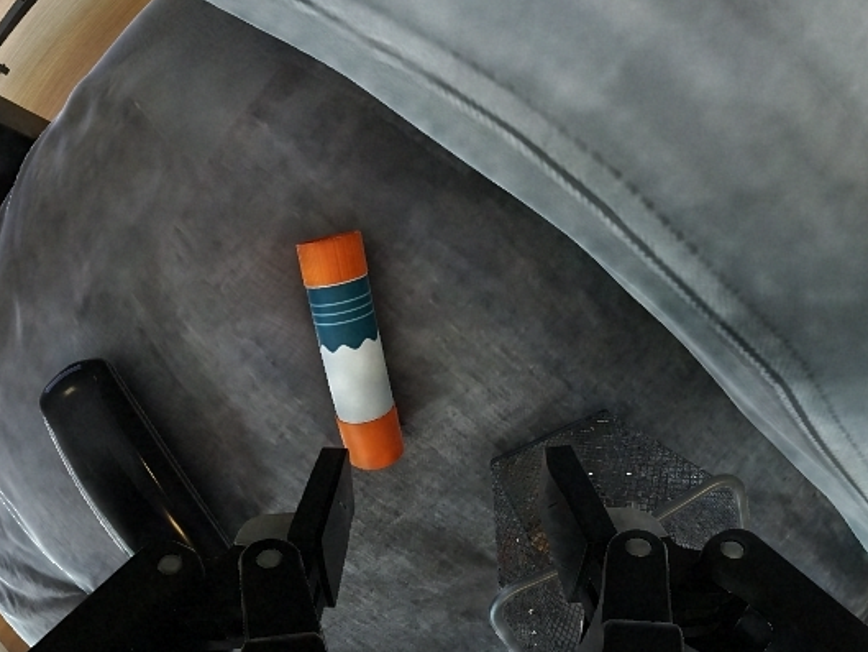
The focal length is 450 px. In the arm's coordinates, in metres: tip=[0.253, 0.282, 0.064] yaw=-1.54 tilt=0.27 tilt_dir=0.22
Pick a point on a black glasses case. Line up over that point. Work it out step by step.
Black glasses case: at (150, 477)
Going straight down, the gripper lands at: (447, 404)
Error right in the image ~ -0.146 m
Error up in the image ~ -0.041 m
Image right, in the arm's axes = (cos(yaw), sin(yaw)) = (cos(-1.54), sin(-1.54)) = (0.031, -1.000)
Image up, in the arm's axes = (-sin(yaw), cos(yaw)) = (1.000, 0.031)
Move = error right * image right + error up * image up = -0.146 * (0.031, -1.000) + (-0.041) * (1.000, 0.031) = (-0.046, 0.145) m
Target = tip + move = (0.253, 0.282) + (-0.046, 0.145) = (0.207, 0.427) m
Length of the move = sqrt((-0.046)**2 + 0.145**2) = 0.152 m
Already lined up (within 0.02 m)? 0.152 >= 0.02, so no
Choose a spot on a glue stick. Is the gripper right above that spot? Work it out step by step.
Glue stick: at (335, 307)
Going straight down, the gripper lands at: (447, 404)
Error right in the image ~ -0.044 m
Error up in the image ~ 0.046 m
Image right, in the arm's axes = (cos(yaw), sin(yaw)) = (cos(-1.54), sin(-1.54)) = (0.031, -1.000)
Image up, in the arm's axes = (-sin(yaw), cos(yaw)) = (1.000, 0.031)
Move = error right * image right + error up * image up = -0.044 * (0.031, -1.000) + 0.046 * (1.000, 0.031) = (0.045, 0.045) m
Target = tip + move = (0.253, 0.282) + (0.045, 0.045) = (0.298, 0.327) m
Length of the move = sqrt(0.045**2 + 0.045**2) = 0.064 m
Lined up (within 0.02 m)? 0.064 >= 0.02, so no
